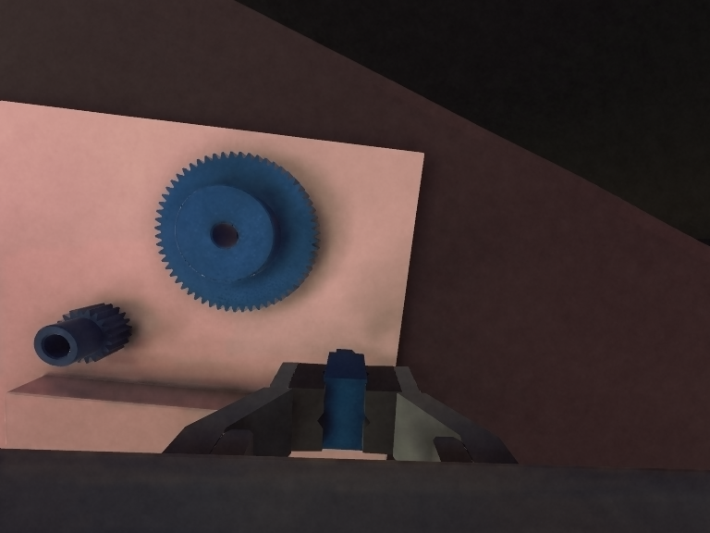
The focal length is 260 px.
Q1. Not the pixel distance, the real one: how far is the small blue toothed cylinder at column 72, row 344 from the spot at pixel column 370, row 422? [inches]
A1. roughly 4 inches

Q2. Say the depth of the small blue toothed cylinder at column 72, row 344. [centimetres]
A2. roughly 9 centimetres

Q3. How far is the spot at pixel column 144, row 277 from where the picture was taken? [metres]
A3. roughly 0.11 metres

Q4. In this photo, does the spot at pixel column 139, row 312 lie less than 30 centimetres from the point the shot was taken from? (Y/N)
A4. Y

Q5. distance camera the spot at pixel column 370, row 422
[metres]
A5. roughly 0.07 metres

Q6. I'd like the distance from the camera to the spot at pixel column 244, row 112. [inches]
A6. roughly 4 inches

